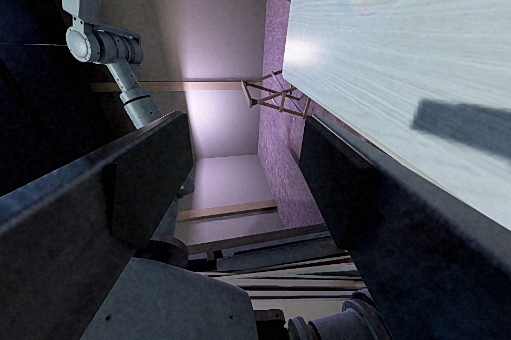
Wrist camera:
- L/R of the surface at [465, 130] w.r.t. gripper: right
- the surface at [452, 100] lateral offset from jaws: 7.1 in right
- the surface at [136, 322] separation from fingertips: 12.0 in
- fingertips to the surface at [465, 130] along approach axis: 2.3 in
- up/down move to align with the surface at [452, 100] (tool frame): 0.3 in up
